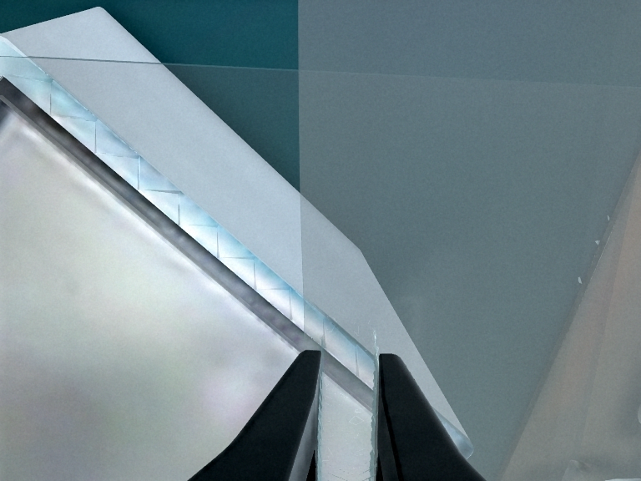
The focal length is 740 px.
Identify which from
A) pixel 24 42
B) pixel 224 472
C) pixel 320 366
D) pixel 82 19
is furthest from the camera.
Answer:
pixel 82 19

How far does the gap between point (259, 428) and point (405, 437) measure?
0.054 feet

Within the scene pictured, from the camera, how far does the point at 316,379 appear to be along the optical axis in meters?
0.10

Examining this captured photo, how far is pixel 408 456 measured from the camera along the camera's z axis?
0.08 meters

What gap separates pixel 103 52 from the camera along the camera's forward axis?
0.18 meters

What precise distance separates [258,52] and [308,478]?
182 millimetres

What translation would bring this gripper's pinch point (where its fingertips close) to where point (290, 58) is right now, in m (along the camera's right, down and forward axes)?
(-0.015, -0.086, 0.141)

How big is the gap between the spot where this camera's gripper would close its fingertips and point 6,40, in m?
0.08

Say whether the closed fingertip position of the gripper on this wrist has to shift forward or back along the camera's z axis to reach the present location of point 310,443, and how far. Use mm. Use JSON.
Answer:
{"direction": "back", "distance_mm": 22}

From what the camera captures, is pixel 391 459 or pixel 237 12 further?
pixel 237 12

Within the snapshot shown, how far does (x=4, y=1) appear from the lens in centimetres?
23.8

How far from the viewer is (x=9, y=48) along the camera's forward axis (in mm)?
123

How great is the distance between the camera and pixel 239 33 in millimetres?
253

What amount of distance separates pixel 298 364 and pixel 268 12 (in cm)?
17.5

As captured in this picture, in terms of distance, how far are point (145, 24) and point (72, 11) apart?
24 mm

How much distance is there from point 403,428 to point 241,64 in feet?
0.63

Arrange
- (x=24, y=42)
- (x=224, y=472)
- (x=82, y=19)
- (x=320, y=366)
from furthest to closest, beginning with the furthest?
(x=82, y=19) → (x=24, y=42) → (x=320, y=366) → (x=224, y=472)

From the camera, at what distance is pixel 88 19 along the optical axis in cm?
20.3

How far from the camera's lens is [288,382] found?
0.322ft

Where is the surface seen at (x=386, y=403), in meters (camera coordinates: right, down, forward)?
(0.008, 0.020, 0.092)

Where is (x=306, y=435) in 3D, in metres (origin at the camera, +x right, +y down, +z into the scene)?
(-0.002, 0.023, 0.089)

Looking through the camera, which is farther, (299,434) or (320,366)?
(320,366)

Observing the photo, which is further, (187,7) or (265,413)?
(187,7)

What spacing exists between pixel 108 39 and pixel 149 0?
48 millimetres

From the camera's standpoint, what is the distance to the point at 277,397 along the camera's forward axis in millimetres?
93

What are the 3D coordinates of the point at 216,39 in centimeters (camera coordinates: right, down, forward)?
(-3.5, -6.8, 25.2)
